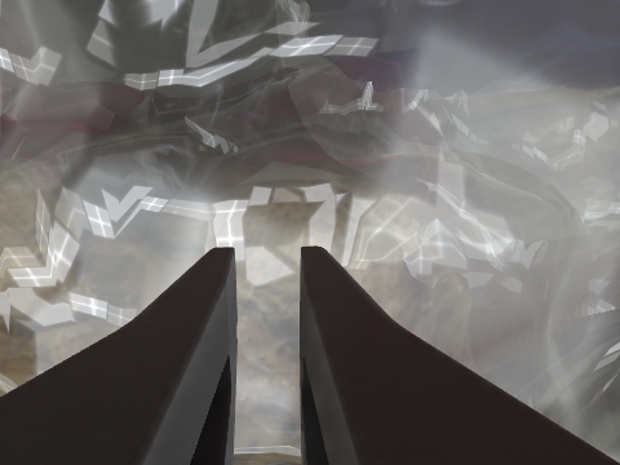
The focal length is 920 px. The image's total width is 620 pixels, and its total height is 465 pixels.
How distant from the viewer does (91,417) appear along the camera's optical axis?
6.2 cm

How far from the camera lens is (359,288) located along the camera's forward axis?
9.5 centimetres

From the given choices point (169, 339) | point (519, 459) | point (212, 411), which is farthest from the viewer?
point (212, 411)

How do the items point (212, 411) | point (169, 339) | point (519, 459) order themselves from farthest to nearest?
point (212, 411), point (169, 339), point (519, 459)

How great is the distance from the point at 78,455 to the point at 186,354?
1.9 cm

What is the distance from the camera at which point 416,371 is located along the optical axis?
71 mm

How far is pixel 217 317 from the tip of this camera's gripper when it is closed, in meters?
0.029

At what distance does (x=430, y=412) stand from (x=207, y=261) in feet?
0.160

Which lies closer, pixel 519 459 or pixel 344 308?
pixel 519 459

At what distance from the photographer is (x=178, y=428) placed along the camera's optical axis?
70 mm

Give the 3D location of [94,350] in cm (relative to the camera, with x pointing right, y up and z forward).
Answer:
(-1.8, -1.0, 7.5)

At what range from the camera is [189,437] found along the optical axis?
0.075 metres

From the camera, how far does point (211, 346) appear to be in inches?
3.44

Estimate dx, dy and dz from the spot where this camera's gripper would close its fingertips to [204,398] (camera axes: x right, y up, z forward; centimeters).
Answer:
(-0.4, -0.8, -3.6)

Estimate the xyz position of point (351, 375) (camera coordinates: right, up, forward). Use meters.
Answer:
(0.003, -0.011, 0.070)

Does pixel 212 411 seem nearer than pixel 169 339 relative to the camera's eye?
No

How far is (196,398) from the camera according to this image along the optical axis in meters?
0.079

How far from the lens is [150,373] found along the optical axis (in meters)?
0.070

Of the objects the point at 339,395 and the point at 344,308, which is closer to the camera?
the point at 339,395

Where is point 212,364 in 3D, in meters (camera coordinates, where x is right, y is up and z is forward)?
(-0.009, -0.013, 0.089)

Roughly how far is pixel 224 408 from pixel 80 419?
46 mm

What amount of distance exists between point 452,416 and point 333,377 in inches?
0.44

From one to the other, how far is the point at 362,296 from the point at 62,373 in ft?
0.109

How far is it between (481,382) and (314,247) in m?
0.048

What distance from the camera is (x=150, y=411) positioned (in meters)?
0.063
